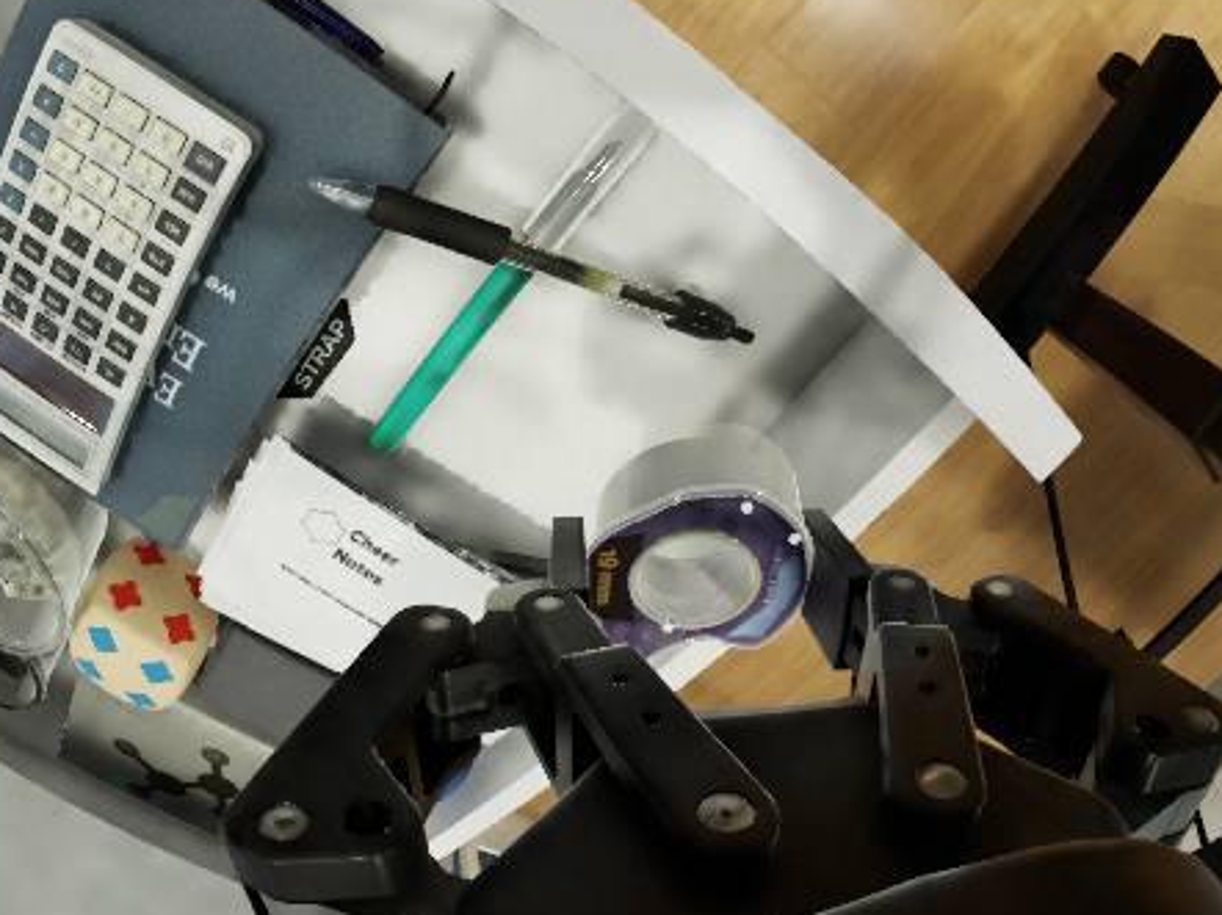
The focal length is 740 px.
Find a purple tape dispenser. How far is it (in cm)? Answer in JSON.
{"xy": [637, 504], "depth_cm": 15.1}
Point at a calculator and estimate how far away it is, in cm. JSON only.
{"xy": [62, 299], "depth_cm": 17.6}
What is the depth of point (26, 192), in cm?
16.1
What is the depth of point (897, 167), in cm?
70.1
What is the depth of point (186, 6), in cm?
15.4
